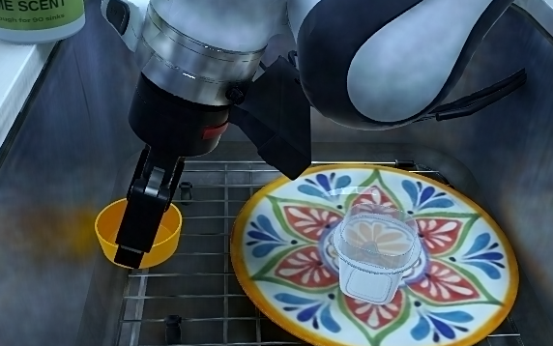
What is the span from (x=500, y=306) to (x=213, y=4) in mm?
342

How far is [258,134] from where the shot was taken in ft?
1.521

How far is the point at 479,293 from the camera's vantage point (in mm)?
550

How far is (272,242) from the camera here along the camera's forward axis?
0.597 metres

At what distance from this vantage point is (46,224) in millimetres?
442

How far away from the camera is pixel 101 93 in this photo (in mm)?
624

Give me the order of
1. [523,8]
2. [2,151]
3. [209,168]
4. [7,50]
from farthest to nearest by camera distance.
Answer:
[209,168] > [523,8] > [7,50] > [2,151]

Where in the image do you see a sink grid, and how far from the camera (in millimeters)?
(186, 191), 684 millimeters

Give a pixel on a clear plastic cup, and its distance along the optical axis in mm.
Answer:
(359, 242), 572 mm

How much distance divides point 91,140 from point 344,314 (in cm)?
26.8

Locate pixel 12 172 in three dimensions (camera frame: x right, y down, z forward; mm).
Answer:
(-155, 0, 385)

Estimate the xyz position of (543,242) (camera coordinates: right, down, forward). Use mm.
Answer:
(233, 60, 546)

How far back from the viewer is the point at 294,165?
1.525 ft

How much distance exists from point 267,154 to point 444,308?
21.3cm

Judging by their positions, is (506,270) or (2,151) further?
(506,270)

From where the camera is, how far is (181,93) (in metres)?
0.448

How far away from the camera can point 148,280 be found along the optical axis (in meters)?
0.599

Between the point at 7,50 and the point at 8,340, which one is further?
the point at 7,50

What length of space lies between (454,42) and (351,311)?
0.262m
